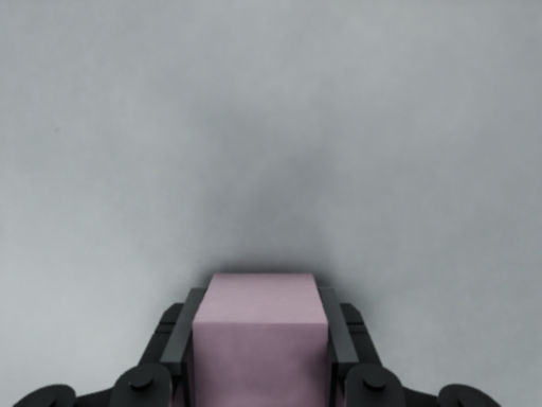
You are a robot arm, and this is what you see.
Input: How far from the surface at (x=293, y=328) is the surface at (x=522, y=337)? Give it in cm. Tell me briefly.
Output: The 3D distance between the surface at (x=522, y=337) and the surface at (x=293, y=328) comes to 9.6 cm.
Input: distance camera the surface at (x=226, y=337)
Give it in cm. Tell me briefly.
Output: From the lens, the surface at (x=226, y=337) is about 9.1 cm away.
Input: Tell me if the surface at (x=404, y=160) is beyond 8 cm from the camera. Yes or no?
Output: yes
